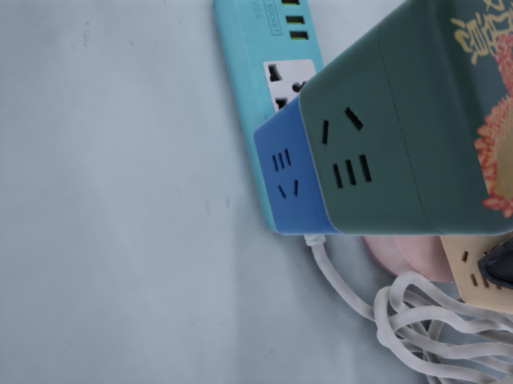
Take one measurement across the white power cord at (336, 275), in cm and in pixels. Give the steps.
Physical size: about 6.0 cm
Opposite edges: (312, 245), (370, 319)
Size in the image = sqrt((370 - 312)^2 + (319 - 245)^2) = 94 px
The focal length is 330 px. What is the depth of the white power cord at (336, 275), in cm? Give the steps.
Distance = focal length * physical size / size in the image = 330 * 6.0 / 94 = 21.1 cm
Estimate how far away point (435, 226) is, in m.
0.08
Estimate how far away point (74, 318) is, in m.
0.16
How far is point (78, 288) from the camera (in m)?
0.16
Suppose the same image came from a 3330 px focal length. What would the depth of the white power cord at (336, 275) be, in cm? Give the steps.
Distance = focal length * physical size / size in the image = 3330 * 6.0 / 94 = 212.6 cm
